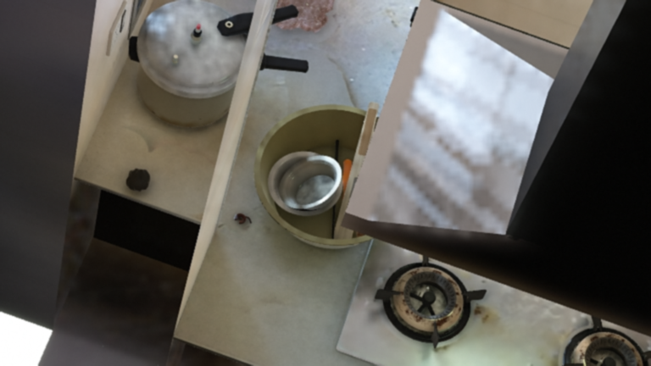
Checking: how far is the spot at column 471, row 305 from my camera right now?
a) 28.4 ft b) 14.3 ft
b)
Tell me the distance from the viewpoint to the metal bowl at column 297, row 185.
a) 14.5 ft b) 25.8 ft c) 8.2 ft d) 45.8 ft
a)
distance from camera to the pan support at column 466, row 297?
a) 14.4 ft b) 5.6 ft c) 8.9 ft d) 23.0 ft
a)
